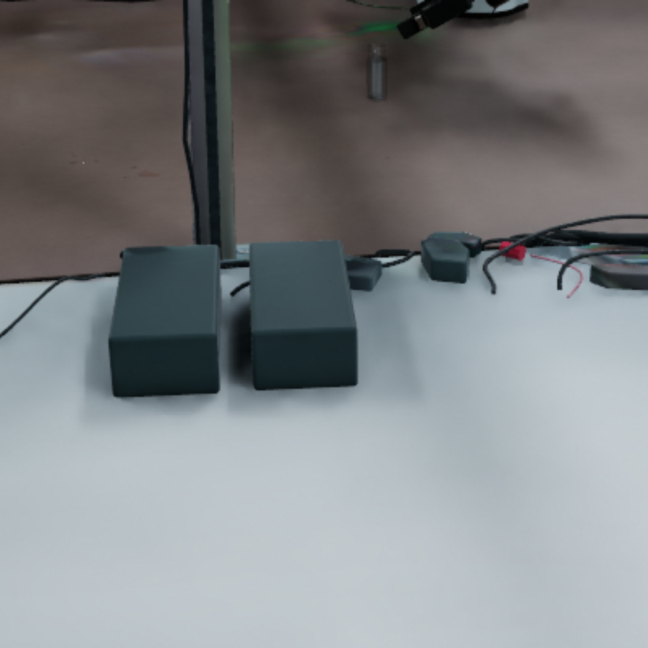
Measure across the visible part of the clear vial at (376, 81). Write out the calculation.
Real size ≈ 7.8 cm
Endpoints: (376, 44), (376, 102)
Size in the image = 102 - 44 = 58 px
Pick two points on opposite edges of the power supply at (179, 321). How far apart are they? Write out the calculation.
Real size ≈ 9.0 cm
Endpoints: (111, 321), (221, 321)
Size in the image = 221 - 111 = 110 px
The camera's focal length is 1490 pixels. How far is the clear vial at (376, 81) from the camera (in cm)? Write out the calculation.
Depth = focal length · real size / size in the image = 1490 · 7.8 / 58 = 200.4 cm
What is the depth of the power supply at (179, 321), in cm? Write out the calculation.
Depth = focal length · real size / size in the image = 1490 · 9.0 / 110 = 121.9 cm
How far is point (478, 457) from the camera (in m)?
1.159
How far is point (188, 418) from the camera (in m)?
1.205
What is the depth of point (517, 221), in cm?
161.7
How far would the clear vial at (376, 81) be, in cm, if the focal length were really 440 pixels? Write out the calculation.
Depth = focal length · real size / size in the image = 440 · 7.8 / 58 = 59.2 cm
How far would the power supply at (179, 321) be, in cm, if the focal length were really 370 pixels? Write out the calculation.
Depth = focal length · real size / size in the image = 370 · 9.0 / 110 = 30.3 cm
